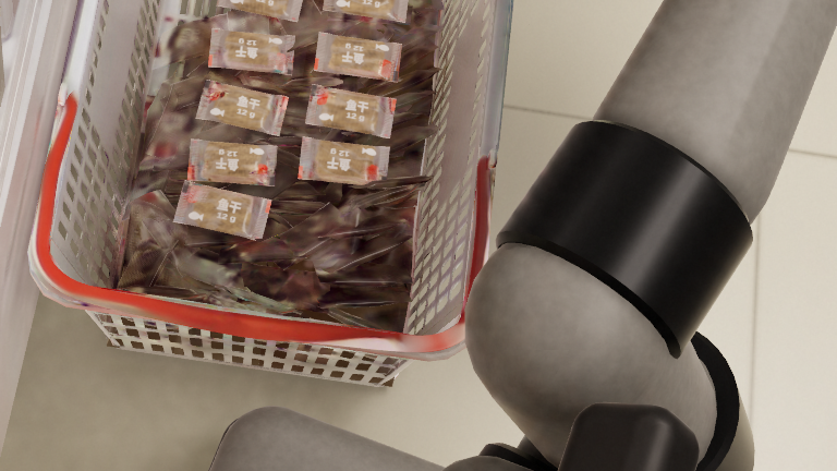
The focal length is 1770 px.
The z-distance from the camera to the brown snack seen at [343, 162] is 4.8 ft.
